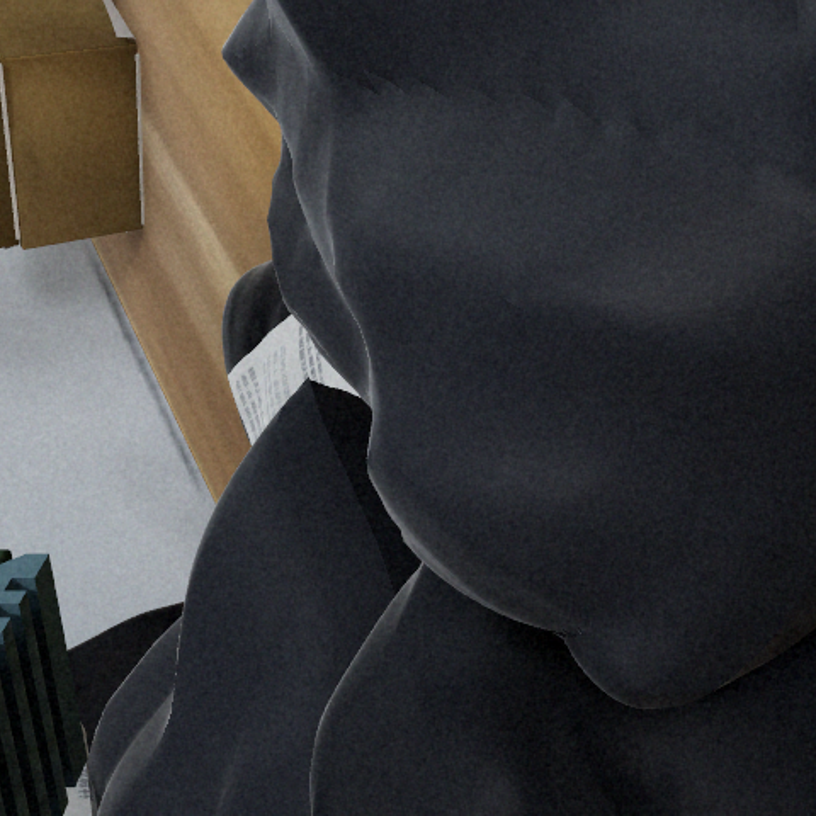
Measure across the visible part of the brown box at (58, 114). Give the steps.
Physical size ~ 7.5 cm
Edges: (8, 124), (140, 98)
Size in pixels = sqrt((140 - 8)**2 + (124 - 98)**2) = 135 px
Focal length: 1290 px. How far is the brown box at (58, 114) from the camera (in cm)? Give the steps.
Distance = focal length * physical size / size in pixels = 1290 * 7.5 / 135 = 71.7 cm
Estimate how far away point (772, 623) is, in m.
0.172
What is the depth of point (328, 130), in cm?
20.6
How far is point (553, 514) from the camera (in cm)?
16.7
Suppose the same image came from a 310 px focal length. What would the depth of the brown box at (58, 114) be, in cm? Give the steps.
Distance = focal length * physical size / size in pixels = 310 * 7.5 / 135 = 17.2 cm
